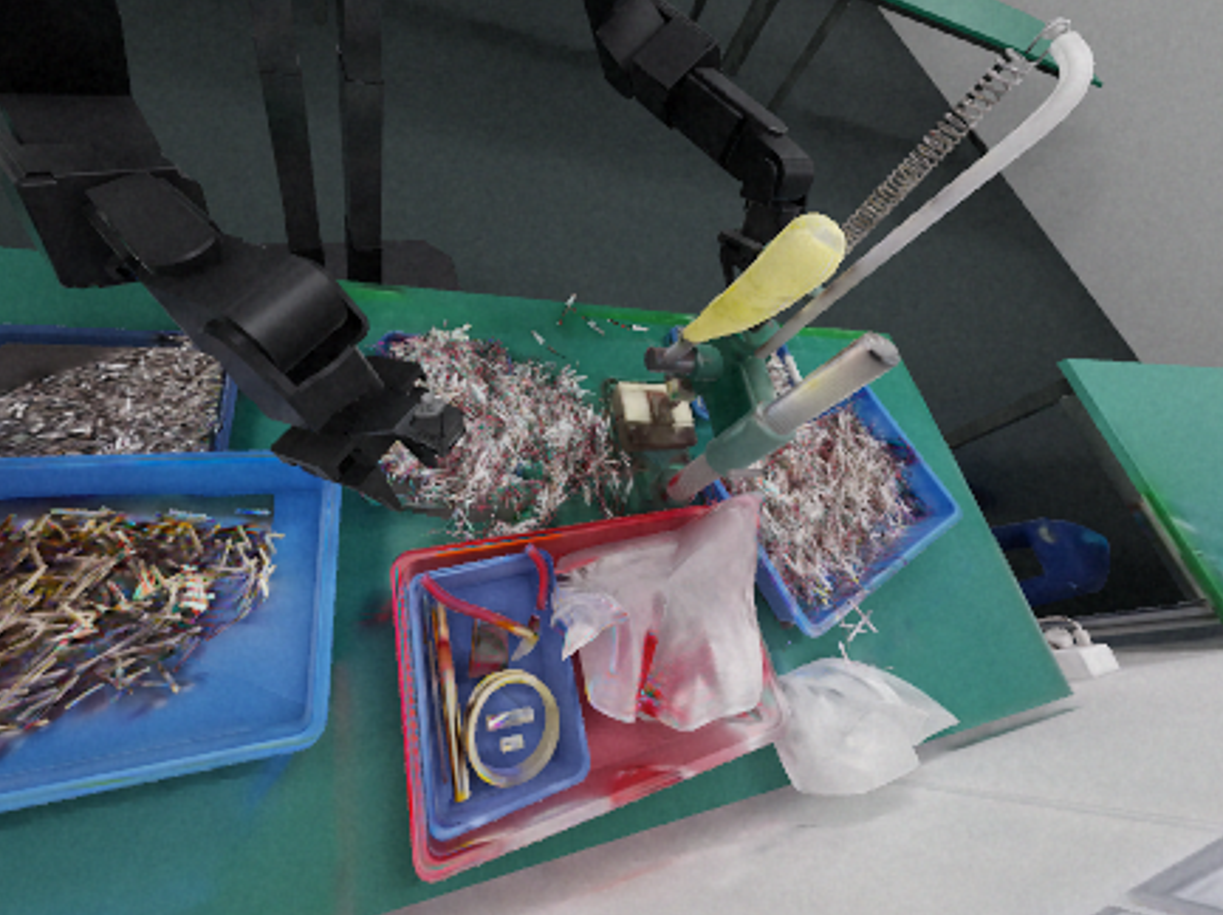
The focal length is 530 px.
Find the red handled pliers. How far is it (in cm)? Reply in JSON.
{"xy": [442, 594], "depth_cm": 49.0}
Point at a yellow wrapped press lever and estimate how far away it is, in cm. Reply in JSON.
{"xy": [758, 295], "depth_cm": 38.6}
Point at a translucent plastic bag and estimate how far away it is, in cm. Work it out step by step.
Pixel: (625, 602)
Edge pixels: (648, 534), (712, 719)
Apparent span = sqrt((712 - 648)**2 + (719 - 534)**2) = 196 px
Actual span ~ 19.5 cm
Depth = focal length * actual span / apparent span = 530 * 19.5 / 196 = 52.7 cm
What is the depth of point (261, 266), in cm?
31.9
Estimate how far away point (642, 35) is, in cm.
74.6
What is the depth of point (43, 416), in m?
0.504
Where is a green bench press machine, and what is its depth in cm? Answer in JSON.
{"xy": [758, 433], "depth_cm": 49.0}
